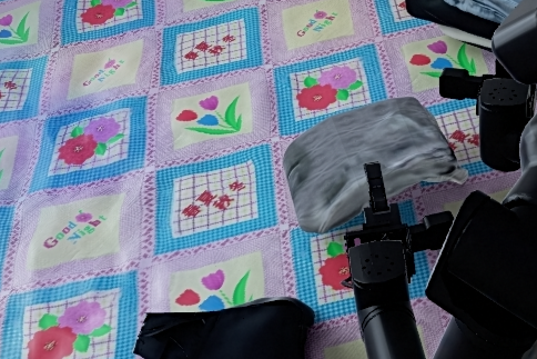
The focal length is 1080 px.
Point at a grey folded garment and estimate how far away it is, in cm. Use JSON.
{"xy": [335, 182], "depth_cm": 181.7}
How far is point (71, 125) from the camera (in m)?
2.190
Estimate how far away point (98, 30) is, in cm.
245.2
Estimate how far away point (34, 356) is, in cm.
171.3
